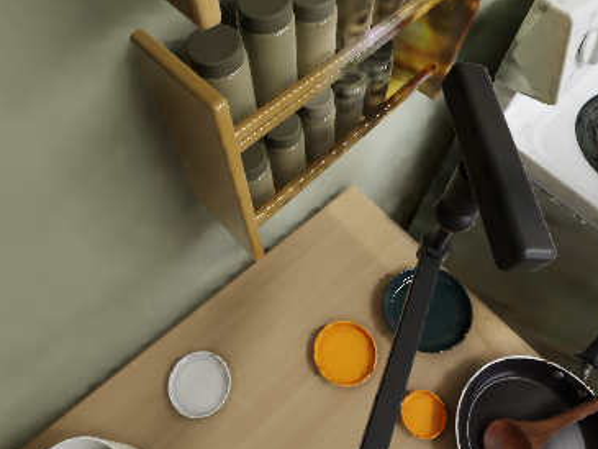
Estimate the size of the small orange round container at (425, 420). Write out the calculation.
Physical size: about 5.9 cm
Opposite edges: (408, 430), (439, 399)
Apparent size = sqrt((439 - 408)^2 + (430 - 399)^2) = 44 px
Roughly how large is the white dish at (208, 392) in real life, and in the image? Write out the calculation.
Physical size: about 8.6 cm
Opposite edges: (169, 384), (231, 384)
Apparent size = 231 - 169 = 62 px
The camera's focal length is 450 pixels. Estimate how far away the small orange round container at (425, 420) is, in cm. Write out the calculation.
Distance from the camera = focal length * physical size / apparent size = 450 * 5.9 / 44 = 60.3 cm
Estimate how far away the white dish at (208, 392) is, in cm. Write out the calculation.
Distance from the camera = focal length * physical size / apparent size = 450 * 8.6 / 62 = 62.4 cm
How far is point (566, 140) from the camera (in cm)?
76.8
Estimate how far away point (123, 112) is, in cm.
34.2
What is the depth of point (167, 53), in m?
0.288
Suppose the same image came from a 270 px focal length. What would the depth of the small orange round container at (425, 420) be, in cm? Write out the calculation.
Distance from the camera = focal length * physical size / apparent size = 270 * 5.9 / 44 = 36.2 cm
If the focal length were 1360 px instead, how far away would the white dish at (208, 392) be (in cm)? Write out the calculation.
Distance from the camera = focal length * physical size / apparent size = 1360 * 8.6 / 62 = 188.6 cm
